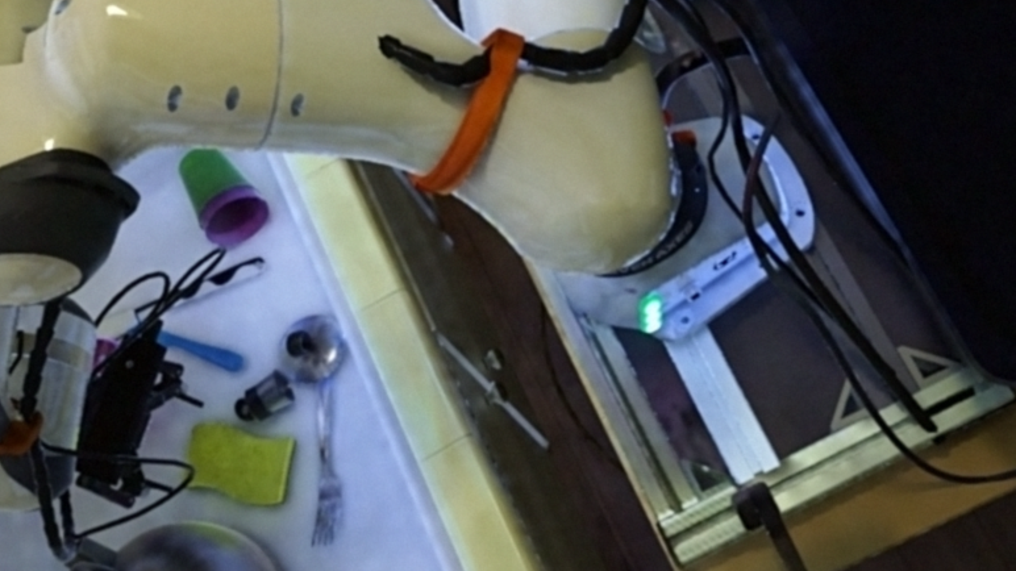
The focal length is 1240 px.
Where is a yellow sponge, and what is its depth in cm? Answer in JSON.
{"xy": [249, 466], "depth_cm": 132.3}
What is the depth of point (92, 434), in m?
1.111
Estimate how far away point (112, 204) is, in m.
0.661
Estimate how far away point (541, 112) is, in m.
0.684
